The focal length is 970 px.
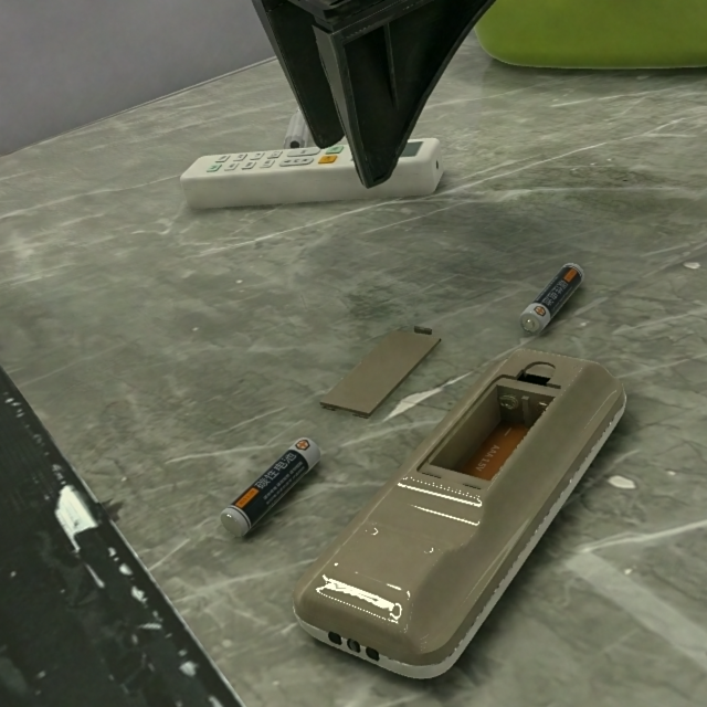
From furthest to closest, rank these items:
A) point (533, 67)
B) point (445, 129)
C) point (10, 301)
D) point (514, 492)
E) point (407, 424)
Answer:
point (533, 67)
point (445, 129)
point (10, 301)
point (407, 424)
point (514, 492)

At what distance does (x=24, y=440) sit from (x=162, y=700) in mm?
159

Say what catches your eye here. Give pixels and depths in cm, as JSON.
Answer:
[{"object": "battery", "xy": [261, 498], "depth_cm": 31.7}, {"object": "beige remote control", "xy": [359, 602], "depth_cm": 25.4}]

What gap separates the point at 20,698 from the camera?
273 millimetres

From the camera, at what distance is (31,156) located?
0.725m

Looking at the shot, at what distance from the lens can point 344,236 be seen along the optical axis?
50.0 cm

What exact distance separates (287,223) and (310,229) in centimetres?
1.8

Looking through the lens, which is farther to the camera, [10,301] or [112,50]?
[112,50]

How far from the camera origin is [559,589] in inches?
10.73

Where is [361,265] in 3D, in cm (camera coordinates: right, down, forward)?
(0.4, -4.2, 46.8)

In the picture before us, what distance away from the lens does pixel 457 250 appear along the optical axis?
0.463 m

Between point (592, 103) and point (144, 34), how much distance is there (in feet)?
1.329

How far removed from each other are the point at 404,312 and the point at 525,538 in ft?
0.541

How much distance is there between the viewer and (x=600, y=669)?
0.247 m

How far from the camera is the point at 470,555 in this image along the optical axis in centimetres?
26.5

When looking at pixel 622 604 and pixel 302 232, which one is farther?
pixel 302 232

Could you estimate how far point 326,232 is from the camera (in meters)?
0.508

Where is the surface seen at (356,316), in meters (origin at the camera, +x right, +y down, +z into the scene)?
(0.001, -0.016, 0.426)
